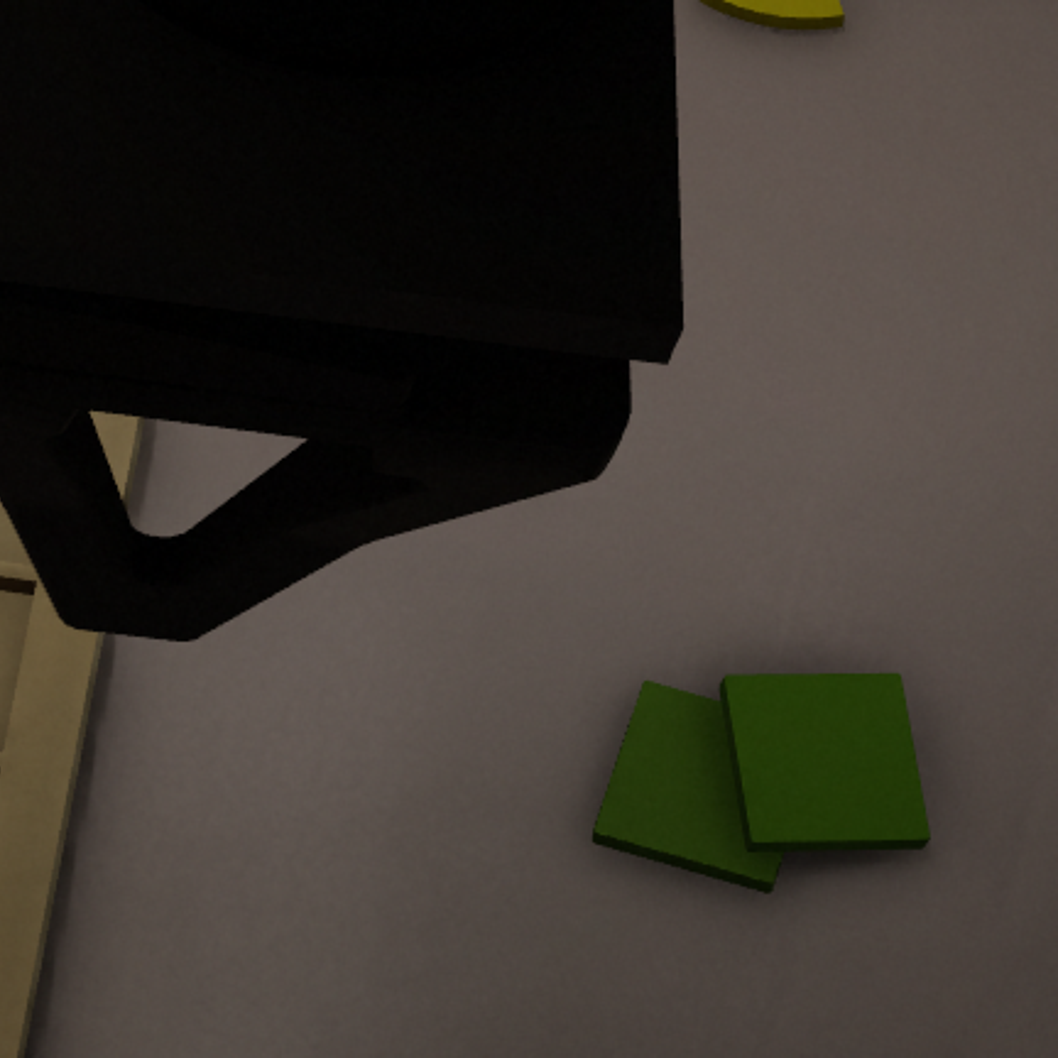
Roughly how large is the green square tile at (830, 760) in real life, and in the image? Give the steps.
Real size: about 2.5 cm
Opposite edges: (732, 763), (915, 759)
Size in the image = sqrt((915 - 732)^2 + (763 - 759)^2) = 183 px
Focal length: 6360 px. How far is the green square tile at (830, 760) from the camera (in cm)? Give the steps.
Depth = focal length * real size / size in the image = 6360 * 2.5 / 183 = 86.9 cm
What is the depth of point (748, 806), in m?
0.828
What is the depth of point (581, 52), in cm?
57.2
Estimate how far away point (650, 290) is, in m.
0.560
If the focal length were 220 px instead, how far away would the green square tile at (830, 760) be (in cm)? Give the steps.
Depth = focal length * real size / size in the image = 220 * 2.5 / 183 = 3.0 cm
